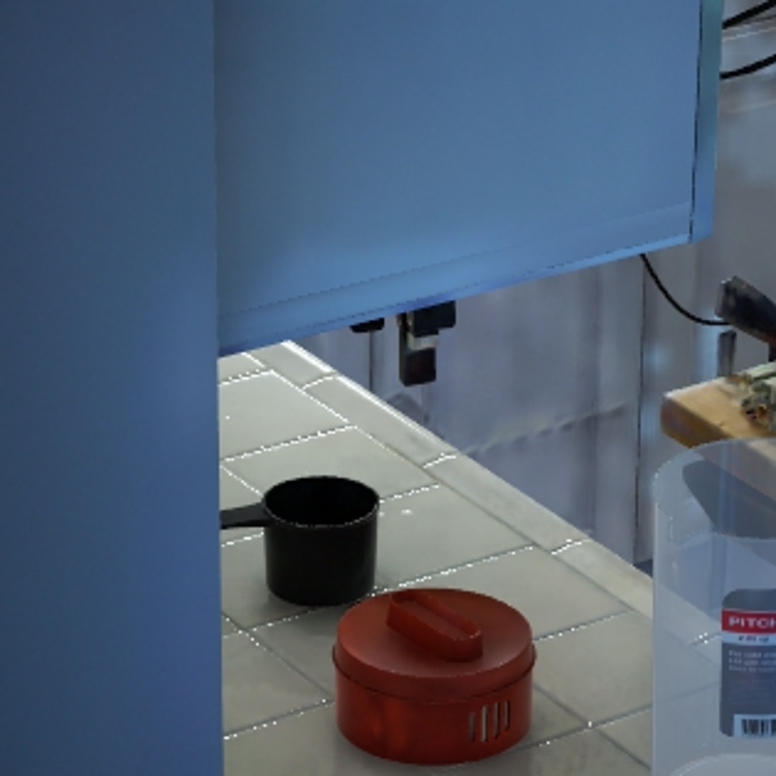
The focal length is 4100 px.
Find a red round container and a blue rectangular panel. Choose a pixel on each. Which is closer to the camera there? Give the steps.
Red round container: pixel (444, 671), depth ≈ 244.5 cm
Blue rectangular panel: pixel (708, 77), depth ≈ 194.4 cm
Comparison: 194.4 < 244.5
Closer to the camera: blue rectangular panel
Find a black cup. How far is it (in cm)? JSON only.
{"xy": [331, 548], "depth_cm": 261.6}
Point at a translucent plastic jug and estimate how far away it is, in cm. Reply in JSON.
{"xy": [774, 683], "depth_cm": 233.4}
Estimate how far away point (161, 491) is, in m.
1.77
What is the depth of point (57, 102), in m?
1.68
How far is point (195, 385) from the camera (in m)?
1.76
